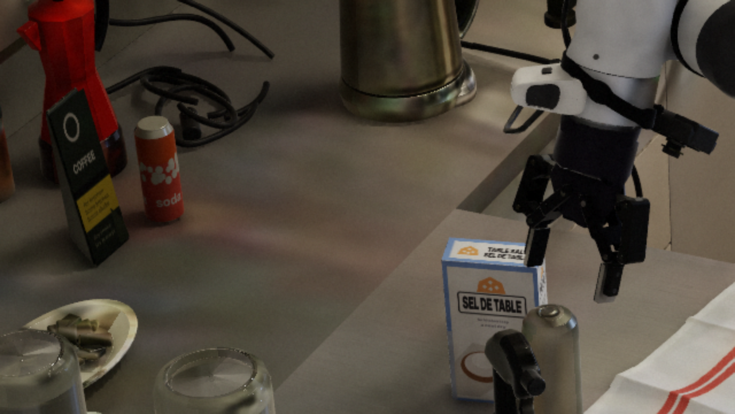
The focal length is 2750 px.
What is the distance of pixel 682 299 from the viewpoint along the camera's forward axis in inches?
116.87

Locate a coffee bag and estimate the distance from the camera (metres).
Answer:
(71, 156), 3.082 metres

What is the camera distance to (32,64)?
3.44 metres

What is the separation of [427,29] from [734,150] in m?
0.85

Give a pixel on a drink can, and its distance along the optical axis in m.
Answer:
[160,150], 3.154 m

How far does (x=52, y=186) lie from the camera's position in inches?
130.10

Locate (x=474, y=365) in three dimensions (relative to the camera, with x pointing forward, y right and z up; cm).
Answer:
(280.7, 11.0, -16.1)

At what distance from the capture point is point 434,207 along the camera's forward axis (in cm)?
318.5

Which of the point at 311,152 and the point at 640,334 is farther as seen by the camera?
the point at 311,152

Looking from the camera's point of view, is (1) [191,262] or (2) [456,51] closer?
(1) [191,262]

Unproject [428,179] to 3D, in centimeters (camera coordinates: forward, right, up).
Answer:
(324.3, 7.2, 3.2)

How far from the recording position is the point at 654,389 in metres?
2.81

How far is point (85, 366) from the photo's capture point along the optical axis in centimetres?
294.0

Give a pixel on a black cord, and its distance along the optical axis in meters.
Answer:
[523, 55], 3.448 meters

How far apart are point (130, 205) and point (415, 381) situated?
0.53 meters

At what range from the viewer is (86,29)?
3228 mm

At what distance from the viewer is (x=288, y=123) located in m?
3.40

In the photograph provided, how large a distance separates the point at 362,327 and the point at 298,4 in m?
0.83

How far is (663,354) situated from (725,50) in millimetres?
538

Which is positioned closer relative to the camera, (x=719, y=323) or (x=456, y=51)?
(x=719, y=323)
